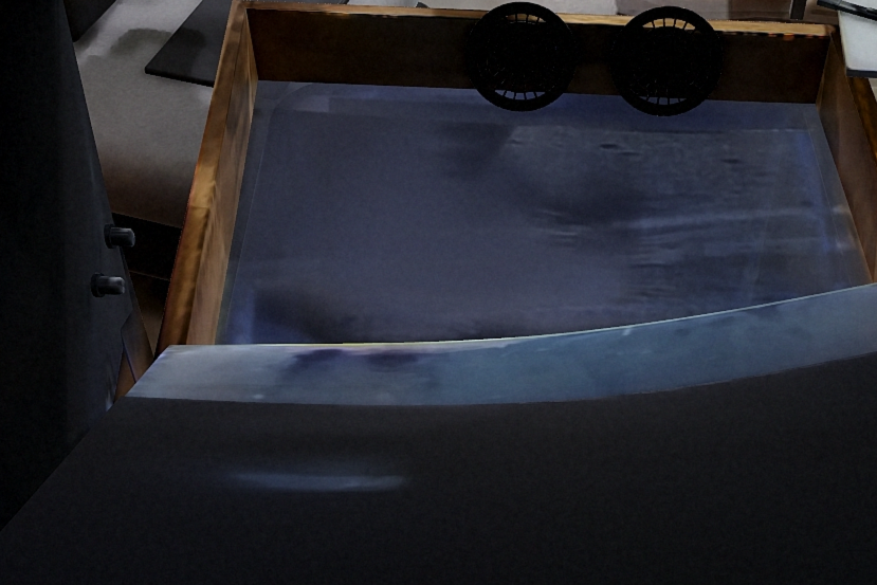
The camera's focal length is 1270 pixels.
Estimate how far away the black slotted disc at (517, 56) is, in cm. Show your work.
Actual span ≈ 9.9 cm
Endpoints: (465, 56), (576, 56)
Span in the image = 576 - 465 = 111 px
Distance from the camera = focal length * actual span / span in the image = 1270 * 9.9 / 111 = 113.3 cm
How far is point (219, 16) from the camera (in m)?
1.355
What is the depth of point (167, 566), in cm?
47.5
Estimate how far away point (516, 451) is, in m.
0.619
